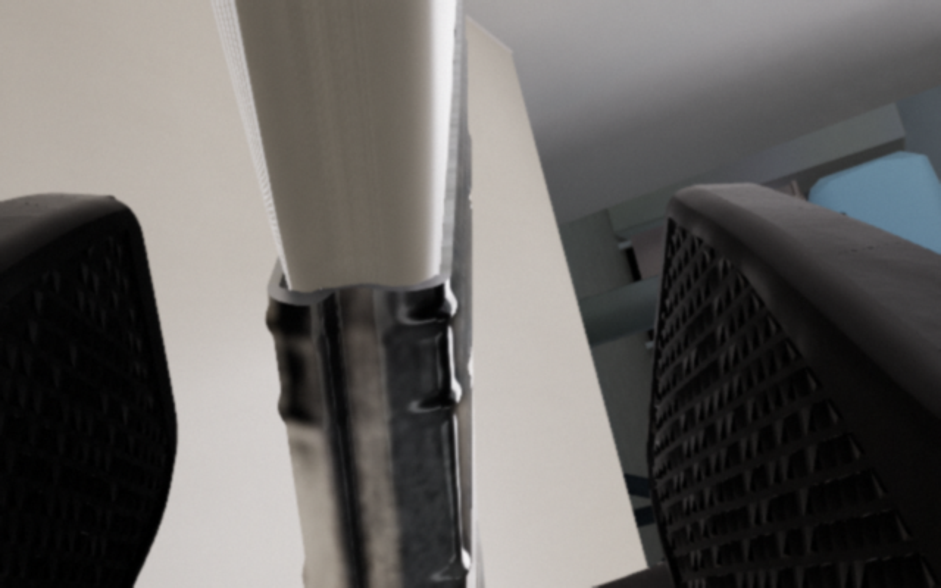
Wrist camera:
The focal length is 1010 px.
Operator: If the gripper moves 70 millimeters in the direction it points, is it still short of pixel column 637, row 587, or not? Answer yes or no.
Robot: no
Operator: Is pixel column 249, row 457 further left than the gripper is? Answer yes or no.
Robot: yes
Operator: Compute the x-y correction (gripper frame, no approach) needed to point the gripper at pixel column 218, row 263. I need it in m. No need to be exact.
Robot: Move 0.08 meters left and 0.12 meters down.
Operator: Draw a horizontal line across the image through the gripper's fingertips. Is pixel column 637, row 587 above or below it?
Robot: In the image, pixel column 637, row 587 is below the gripper's fingertips.
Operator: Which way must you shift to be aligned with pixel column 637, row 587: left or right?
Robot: It's right for pixel column 637, row 587.
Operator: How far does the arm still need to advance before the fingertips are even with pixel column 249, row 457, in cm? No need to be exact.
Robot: Close to 21 centimeters.
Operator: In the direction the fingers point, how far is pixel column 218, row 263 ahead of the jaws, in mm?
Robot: I'd say 257 millimeters.
